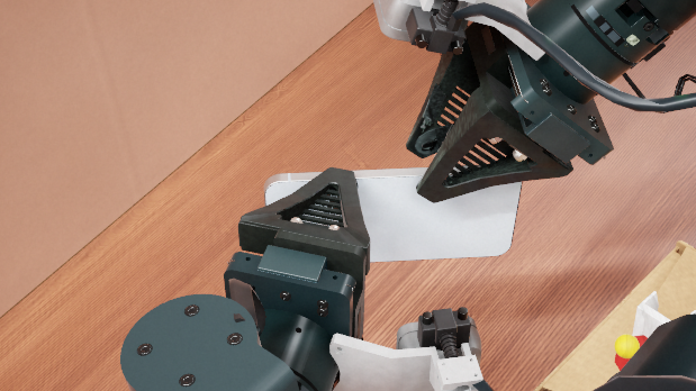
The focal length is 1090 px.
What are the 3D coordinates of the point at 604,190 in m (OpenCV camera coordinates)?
(0.210, -0.004, 0.893)

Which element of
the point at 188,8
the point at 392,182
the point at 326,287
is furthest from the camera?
the point at 188,8

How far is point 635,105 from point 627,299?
21.8cm

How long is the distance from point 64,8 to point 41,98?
0.220 feet

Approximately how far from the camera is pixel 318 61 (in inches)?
41.12

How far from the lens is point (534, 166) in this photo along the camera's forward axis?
0.574 m

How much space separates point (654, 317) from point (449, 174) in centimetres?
18.6

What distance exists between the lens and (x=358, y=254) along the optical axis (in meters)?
0.536

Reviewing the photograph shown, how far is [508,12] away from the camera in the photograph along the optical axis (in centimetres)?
47.7

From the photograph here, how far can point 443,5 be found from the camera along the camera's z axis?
0.509 meters

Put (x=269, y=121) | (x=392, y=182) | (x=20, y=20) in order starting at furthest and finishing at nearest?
(x=269, y=121) > (x=20, y=20) > (x=392, y=182)

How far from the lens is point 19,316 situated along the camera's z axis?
0.837 metres

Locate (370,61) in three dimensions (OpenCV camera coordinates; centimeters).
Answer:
(2.1, -12.8, 103.9)

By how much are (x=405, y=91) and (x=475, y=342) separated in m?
0.477

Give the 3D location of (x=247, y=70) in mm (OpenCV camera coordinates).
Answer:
(-90, -112, 976)

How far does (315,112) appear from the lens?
0.989 metres

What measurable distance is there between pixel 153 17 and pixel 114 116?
3.27 inches

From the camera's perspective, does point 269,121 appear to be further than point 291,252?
Yes

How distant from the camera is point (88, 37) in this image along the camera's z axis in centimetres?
80.0

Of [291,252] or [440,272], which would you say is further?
[440,272]

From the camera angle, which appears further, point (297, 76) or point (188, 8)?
point (297, 76)

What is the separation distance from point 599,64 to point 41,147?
0.440m

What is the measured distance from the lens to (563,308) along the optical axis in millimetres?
807
